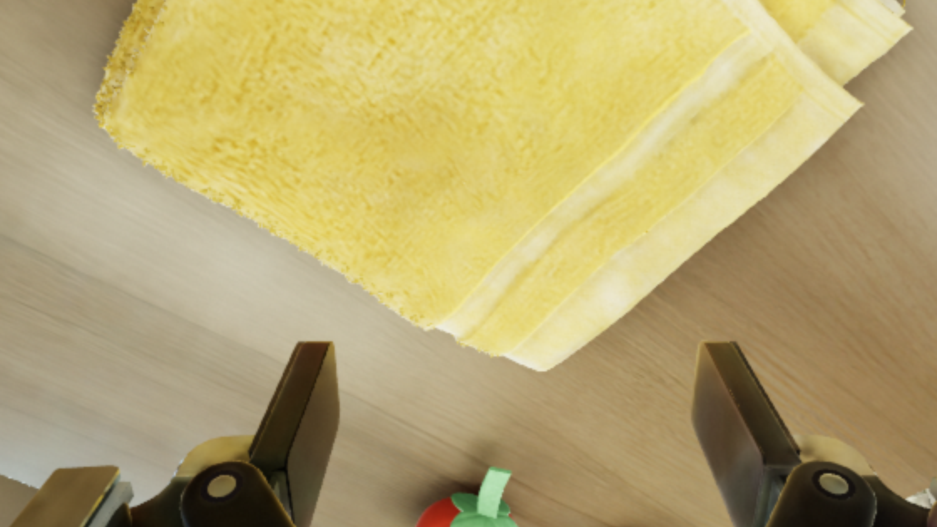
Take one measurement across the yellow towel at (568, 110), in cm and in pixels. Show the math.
Physical size ≈ 21.7 cm
Opposite edges: (93, 110), (856, 110)
Size in the image = 856 - 93 = 763 px
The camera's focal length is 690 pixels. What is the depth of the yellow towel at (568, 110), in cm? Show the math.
Depth = focal length · physical size / size in the image = 690 · 21.7 / 763 = 19.6 cm
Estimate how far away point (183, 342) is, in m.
0.285
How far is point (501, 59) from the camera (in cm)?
18.7
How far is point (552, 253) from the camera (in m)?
0.227
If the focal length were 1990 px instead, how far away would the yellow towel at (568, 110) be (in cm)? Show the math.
Depth = focal length · physical size / size in the image = 1990 · 21.7 / 763 = 56.6 cm
